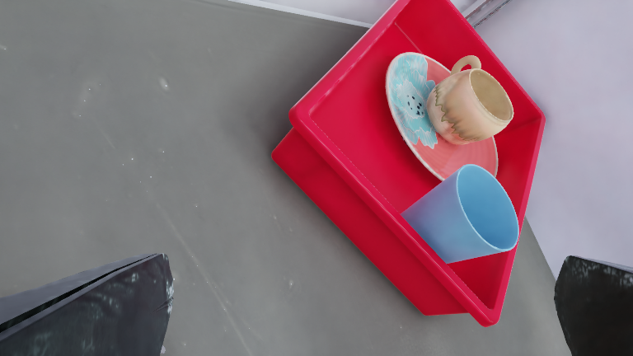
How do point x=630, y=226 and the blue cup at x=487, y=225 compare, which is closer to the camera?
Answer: blue cup at x=487, y=225
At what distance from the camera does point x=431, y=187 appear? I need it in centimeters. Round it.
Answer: 70
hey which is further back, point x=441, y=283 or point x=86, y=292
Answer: point x=441, y=283
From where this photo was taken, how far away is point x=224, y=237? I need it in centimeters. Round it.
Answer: 48
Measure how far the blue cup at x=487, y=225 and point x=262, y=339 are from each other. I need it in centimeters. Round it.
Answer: 26
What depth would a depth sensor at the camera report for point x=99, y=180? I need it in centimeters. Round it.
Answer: 43
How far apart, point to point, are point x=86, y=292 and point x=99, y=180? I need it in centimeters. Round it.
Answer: 39
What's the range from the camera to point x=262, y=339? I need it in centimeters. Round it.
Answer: 46
